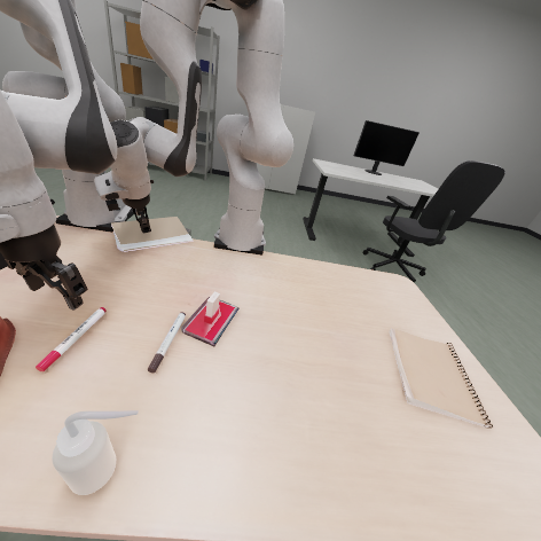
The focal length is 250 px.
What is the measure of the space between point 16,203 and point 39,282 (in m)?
0.216

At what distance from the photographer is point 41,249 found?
357 mm

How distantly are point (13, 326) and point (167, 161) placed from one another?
472 mm

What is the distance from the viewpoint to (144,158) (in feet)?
1.923

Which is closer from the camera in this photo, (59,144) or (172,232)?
(59,144)

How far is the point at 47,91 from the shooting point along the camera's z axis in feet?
1.881

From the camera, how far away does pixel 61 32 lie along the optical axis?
327 millimetres

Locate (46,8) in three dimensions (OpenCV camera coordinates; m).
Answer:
(-0.311, -0.359, 0.316)

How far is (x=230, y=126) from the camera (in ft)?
2.222

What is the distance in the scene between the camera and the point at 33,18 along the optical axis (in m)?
0.329

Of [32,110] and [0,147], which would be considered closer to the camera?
[0,147]

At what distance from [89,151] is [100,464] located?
0.411 meters

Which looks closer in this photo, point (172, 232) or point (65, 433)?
point (65, 433)

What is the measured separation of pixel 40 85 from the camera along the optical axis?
566 mm

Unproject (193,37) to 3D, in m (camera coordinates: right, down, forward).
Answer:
(-0.179, -0.514, 0.520)

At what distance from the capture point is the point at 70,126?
0.329 m

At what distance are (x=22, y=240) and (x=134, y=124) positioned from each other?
373 mm

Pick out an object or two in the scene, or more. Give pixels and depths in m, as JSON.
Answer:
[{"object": "brown spiral notebook", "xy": [415, 361], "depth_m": 0.590}, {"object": "white wash bottle", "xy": [86, 479], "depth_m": 0.284}]
